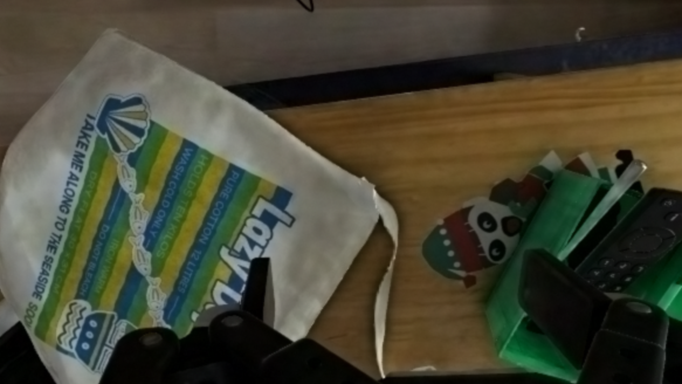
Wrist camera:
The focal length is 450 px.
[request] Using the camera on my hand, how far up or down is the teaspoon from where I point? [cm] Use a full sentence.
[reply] The gripper-frame vertical offset from the gripper line to the teaspoon comes out to 1.6 cm up.
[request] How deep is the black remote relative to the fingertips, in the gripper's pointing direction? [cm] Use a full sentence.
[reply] Along the gripper's pointing direction, the black remote lies ahead of the fingertips by 9.8 cm.
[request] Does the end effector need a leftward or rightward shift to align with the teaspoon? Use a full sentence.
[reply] For alignment with the teaspoon, the direction of travel is right.
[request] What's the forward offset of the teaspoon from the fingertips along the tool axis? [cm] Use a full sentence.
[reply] The gripper's remaining advance to be level with the teaspoon is 9.5 cm.
